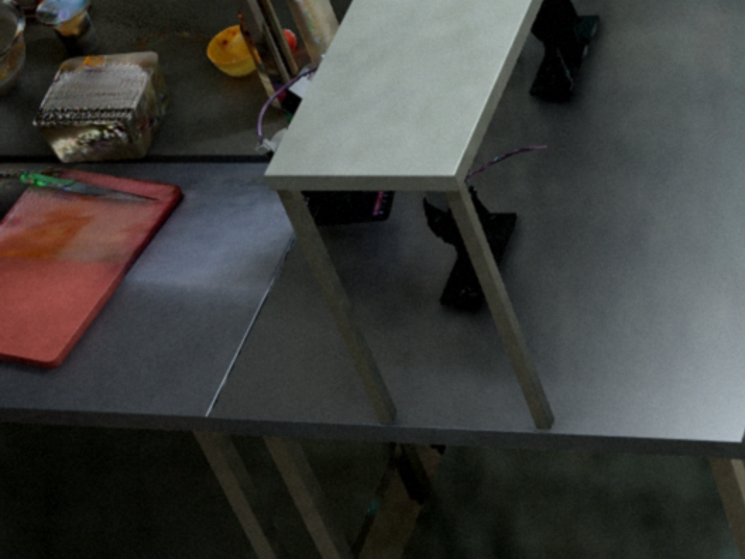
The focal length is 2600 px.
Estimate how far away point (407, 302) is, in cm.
435.1
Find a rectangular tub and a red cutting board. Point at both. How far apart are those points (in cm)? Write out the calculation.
Rectangular tub: pixel (86, 140), depth ≈ 481.5 cm
Red cutting board: pixel (88, 240), depth ≈ 468.5 cm
Difference in the image plane ≈ 18.9 cm
Depth difference = 481.5 − 468.5 = 13.0 cm
Distance = √(difference in the image plane² + depth difference²) = √(18.9² + 13.0²) = 22.9 cm
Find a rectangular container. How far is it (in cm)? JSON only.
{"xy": [98, 91], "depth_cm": 483.4}
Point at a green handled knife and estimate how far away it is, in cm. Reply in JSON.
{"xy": [86, 189], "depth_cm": 478.1}
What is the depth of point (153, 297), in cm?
455.0
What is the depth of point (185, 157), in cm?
479.8
